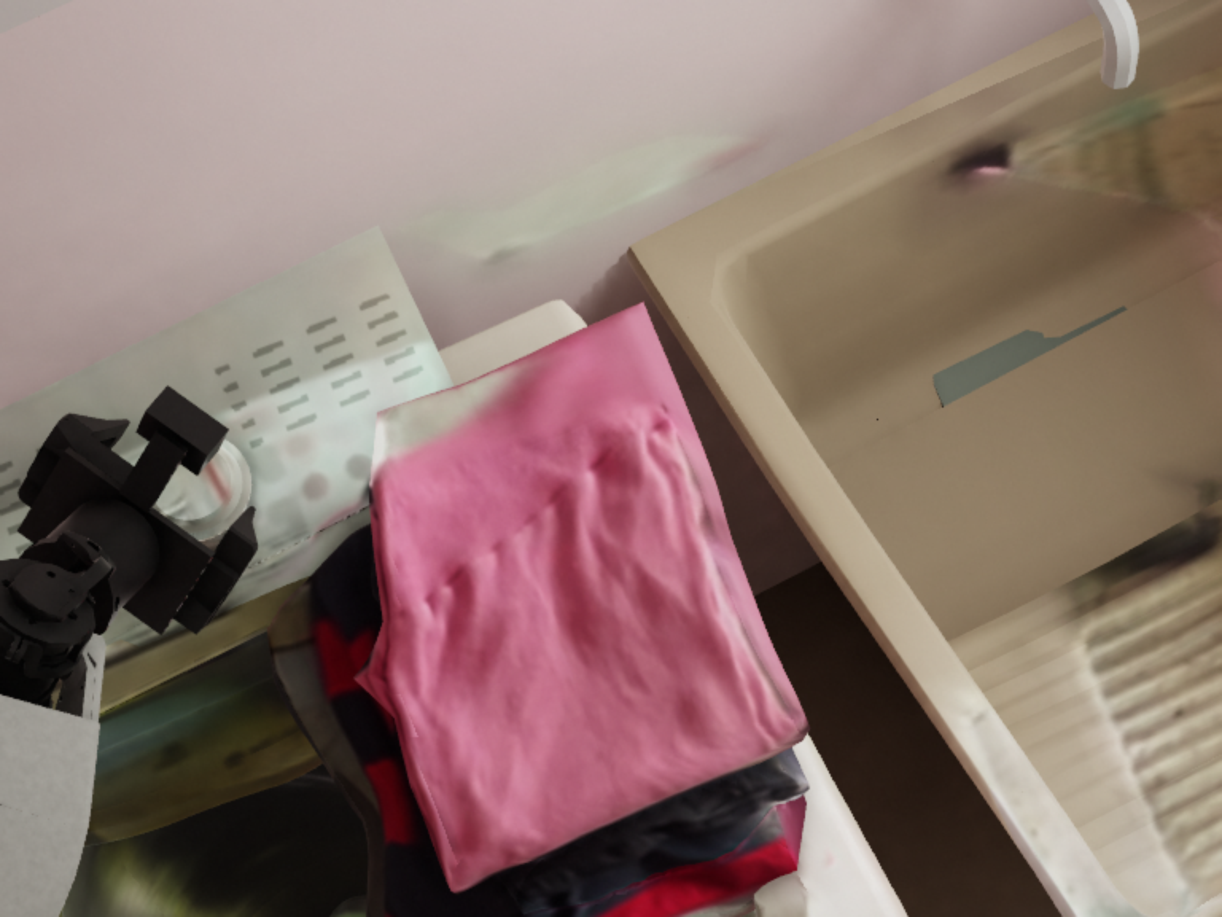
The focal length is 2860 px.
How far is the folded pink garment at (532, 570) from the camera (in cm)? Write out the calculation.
Real span: about 27.5 cm
Edge pixels: (455, 385), (633, 814)
Apparent span = sqrt((633 - 455)^2 + (814 - 385)^2) = 464 px
Depth = focal length * real span / apparent span = 2860 * 27.5 / 464 = 169.5 cm
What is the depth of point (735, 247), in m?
1.97
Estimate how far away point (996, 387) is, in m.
2.21
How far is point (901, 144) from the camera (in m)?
2.00
